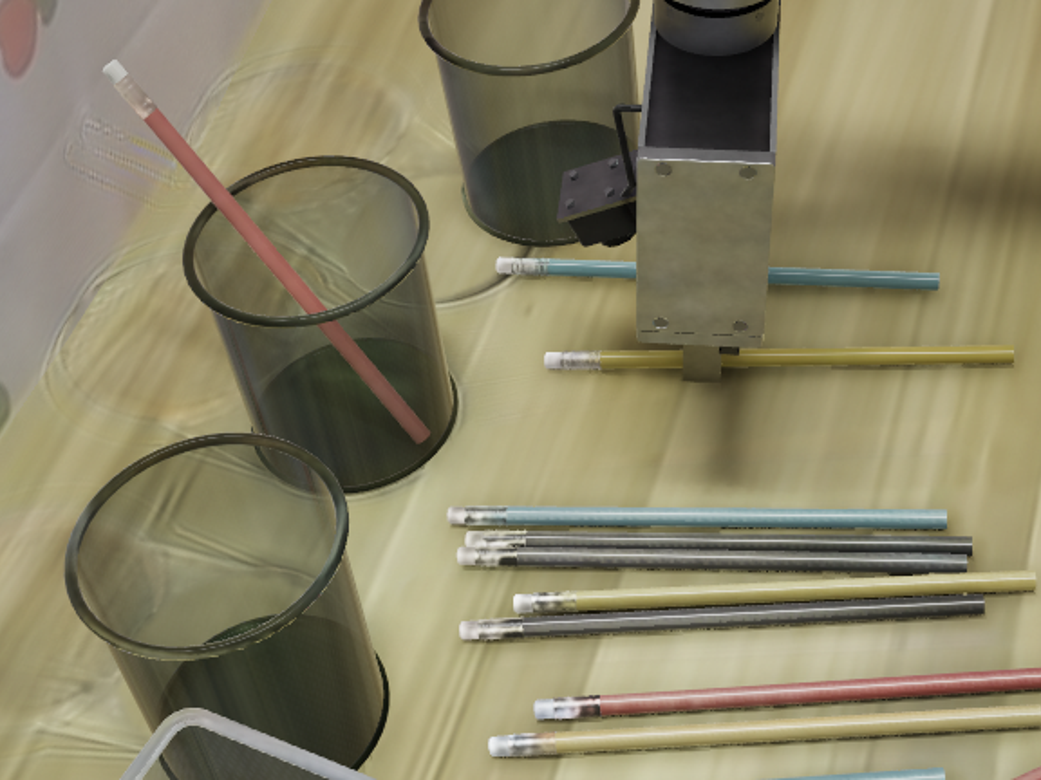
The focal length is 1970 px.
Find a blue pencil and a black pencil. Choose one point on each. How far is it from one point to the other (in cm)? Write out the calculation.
Blue pencil: at (694, 520), depth ≈ 73.1 cm
Black pencil: at (844, 540), depth ≈ 71.4 cm
Difference in the image plane ≈ 5.4 cm
Depth difference = 73.1 − 71.4 = 1.7 cm
Total distance = √(difference in the image plane² + depth difference²) = √(5.4² + 1.7²) = 5.7 cm
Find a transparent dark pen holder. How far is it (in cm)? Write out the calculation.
Pixel: (194, 553)
Edges: (107, 642), (355, 585)
Size in the image = √((355 − 107)² + (642 − 585)²) = 254 px
Actual size ≈ 8.3 cm
Distance from the camera = focal length × actual size ÷ size in the image = 1970 × 8.3 ÷ 254 = 64.4 cm
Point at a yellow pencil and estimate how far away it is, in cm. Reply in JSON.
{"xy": [747, 358], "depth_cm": 78.5}
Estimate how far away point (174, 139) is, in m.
0.726
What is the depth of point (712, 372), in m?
0.781
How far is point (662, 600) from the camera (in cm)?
70.7
